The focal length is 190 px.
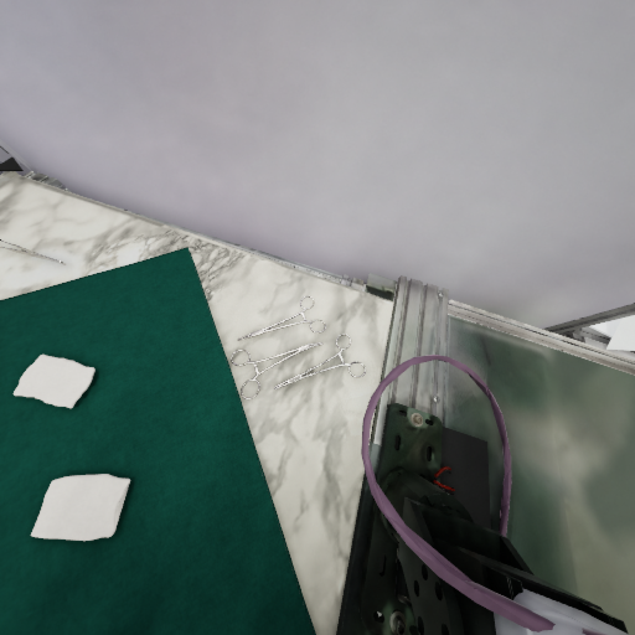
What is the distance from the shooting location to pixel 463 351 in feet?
1.001

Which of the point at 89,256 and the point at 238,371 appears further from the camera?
the point at 89,256

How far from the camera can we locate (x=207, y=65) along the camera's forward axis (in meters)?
0.180

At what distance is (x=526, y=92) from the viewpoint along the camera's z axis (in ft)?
0.479

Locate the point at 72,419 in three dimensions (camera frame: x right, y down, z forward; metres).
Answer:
(-0.282, 0.118, 0.223)

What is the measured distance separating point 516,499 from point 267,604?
30.0cm

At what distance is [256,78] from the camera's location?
7.06 inches

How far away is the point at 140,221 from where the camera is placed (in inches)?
13.39

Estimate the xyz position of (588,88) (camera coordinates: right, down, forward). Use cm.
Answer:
(19.3, -16.3, 13.8)

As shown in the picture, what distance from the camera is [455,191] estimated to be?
0.215 m

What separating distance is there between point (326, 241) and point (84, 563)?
0.457m

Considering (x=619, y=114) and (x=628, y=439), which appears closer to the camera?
(x=619, y=114)

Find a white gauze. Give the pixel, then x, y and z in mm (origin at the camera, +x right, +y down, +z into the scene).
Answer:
(58, 388), at (-304, 84, 228)

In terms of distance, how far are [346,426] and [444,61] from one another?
0.352 meters

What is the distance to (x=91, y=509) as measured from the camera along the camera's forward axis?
19.2cm

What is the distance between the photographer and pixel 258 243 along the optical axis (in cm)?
38.8

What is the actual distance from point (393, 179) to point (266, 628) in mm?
466

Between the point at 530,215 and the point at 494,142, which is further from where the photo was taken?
the point at 530,215
